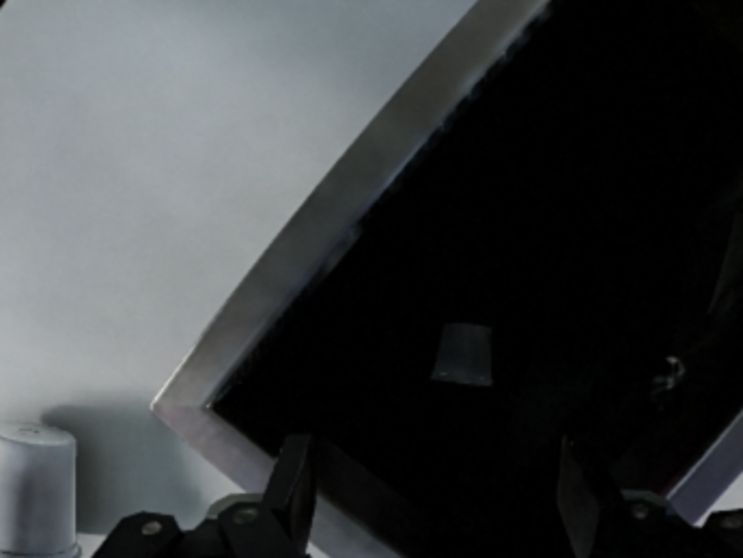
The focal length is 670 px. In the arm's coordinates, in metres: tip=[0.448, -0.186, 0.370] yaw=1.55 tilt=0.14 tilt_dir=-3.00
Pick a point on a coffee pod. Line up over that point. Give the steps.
Coffee pod: at (11, 459)
Going straight down, the gripper lands at: (426, 306)
Offset right in the picture ≈ -0.143 m
Offset up in the picture ≈ -0.012 m
Picture right, in the arm's axes = (cos(yaw), sin(yaw)) = (cos(1.55), sin(1.55)) = (0.021, 1.000)
Picture up, in the arm's axes = (-sin(yaw), cos(yaw)) = (-1.000, 0.021)
Move = offset right * picture right + offset up * picture up = -0.143 * (0.021, 1.000) + (-0.012) * (-1.000, 0.021) = (0.009, -0.143) m
New position = tip + move = (0.448, -0.186) + (0.009, -0.143) = (0.457, -0.329) m
Distance to move = sqrt(0.009^2 + (-0.143)^2) = 0.143 m
Lined up before the move (within 0.02 m)? 0.143 >= 0.02, so no
